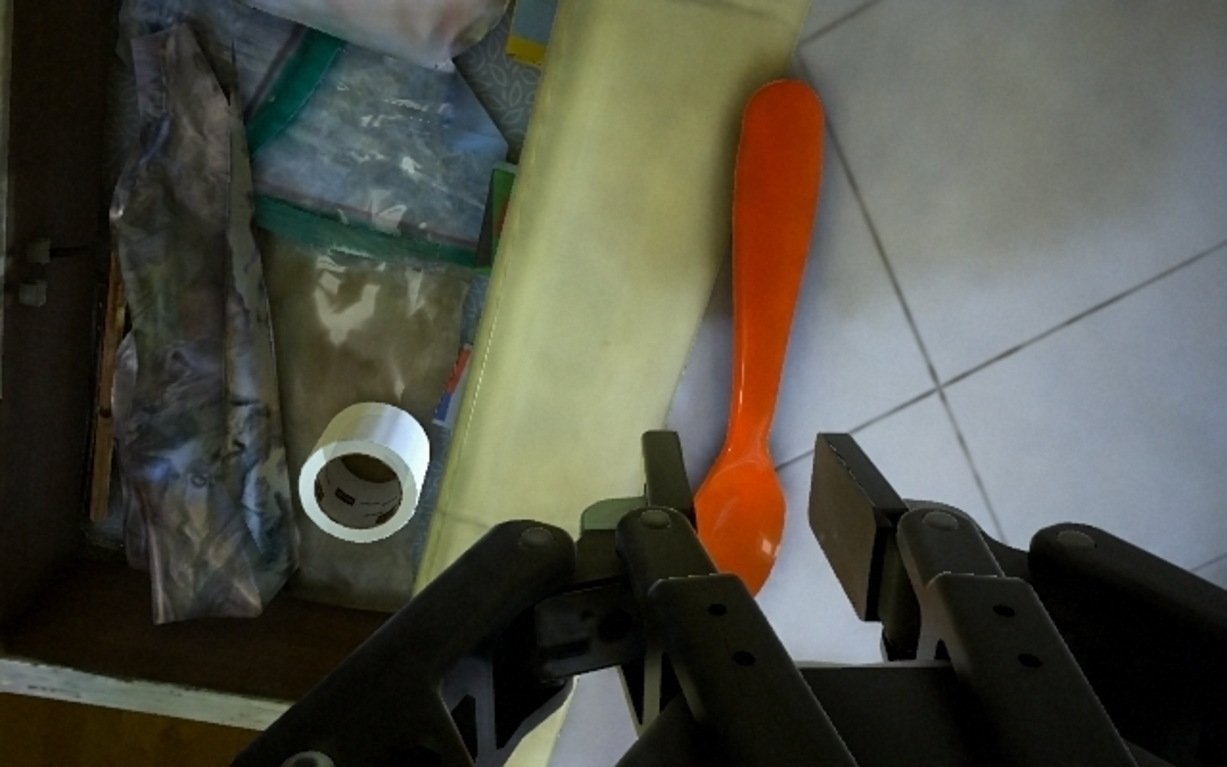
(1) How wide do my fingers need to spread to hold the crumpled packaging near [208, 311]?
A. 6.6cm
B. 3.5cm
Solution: A
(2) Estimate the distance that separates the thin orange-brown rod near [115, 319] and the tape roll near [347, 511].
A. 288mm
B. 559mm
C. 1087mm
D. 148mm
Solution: D
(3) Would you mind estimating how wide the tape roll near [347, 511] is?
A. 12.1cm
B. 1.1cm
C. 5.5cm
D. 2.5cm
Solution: C
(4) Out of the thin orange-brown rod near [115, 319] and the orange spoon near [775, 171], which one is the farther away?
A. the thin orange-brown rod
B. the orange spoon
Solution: A
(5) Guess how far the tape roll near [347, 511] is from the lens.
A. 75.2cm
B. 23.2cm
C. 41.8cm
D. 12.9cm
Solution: C
